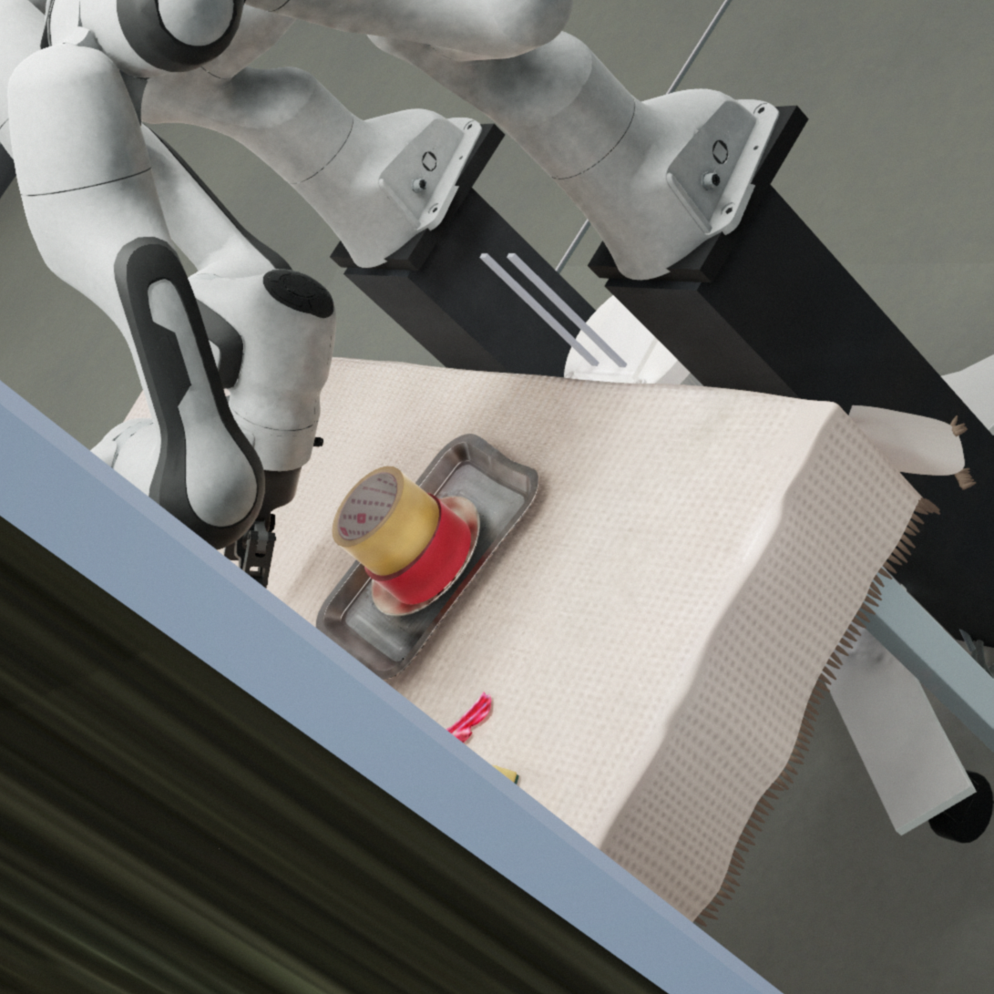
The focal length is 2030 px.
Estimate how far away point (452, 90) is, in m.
1.922
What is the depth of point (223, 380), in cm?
190.3
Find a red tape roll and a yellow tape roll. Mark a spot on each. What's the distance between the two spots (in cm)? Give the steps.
Red tape roll: at (439, 552), depth ≈ 194.5 cm
Yellow tape roll: at (400, 511), depth ≈ 192.0 cm
Offset in the image plane ≈ 5.5 cm
Depth offset = 194.5 − 192.0 = 2.5 cm
Total distance = √(offset in the image plane² + depth offset²) = √(5.5² + 2.5²) = 6.0 cm
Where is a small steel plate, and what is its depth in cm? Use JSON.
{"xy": [467, 514], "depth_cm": 200.2}
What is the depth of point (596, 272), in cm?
209.9
